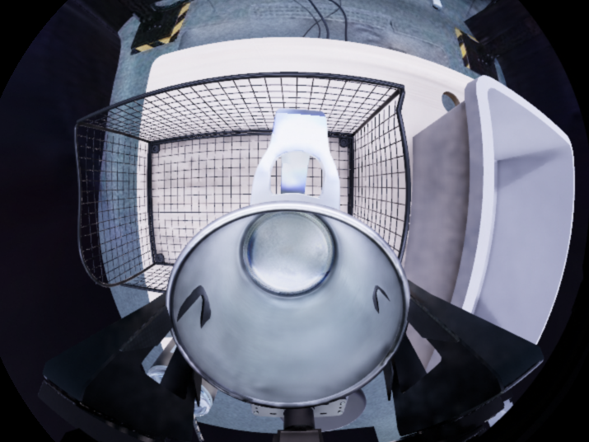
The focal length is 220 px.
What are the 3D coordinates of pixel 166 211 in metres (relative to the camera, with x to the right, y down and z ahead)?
(-0.205, -0.016, 0.313)

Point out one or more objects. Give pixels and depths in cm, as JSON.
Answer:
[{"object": "black wire mesh basket", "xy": [156, 148], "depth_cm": 29.5}, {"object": "mug", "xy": [318, 336], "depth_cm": 11.6}]

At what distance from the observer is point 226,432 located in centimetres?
109.8

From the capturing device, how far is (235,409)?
1.102m

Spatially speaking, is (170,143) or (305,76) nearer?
(305,76)

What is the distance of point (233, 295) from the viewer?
0.426ft

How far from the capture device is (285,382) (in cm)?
8.5

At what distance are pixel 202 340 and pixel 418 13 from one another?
5.584 feet

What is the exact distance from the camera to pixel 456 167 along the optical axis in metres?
0.187

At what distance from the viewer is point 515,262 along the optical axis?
255 millimetres

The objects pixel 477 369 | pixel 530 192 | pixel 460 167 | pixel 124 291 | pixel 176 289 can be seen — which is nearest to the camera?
pixel 477 369

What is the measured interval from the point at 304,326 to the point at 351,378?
0.057 meters

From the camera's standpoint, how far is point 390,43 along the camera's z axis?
0.814 m

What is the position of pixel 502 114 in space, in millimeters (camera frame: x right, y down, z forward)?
(242, -127, 153)

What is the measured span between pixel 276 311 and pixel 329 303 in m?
0.039

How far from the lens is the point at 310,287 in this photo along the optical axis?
0.552 ft

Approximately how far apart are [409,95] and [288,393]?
406 millimetres

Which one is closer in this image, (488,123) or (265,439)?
(488,123)
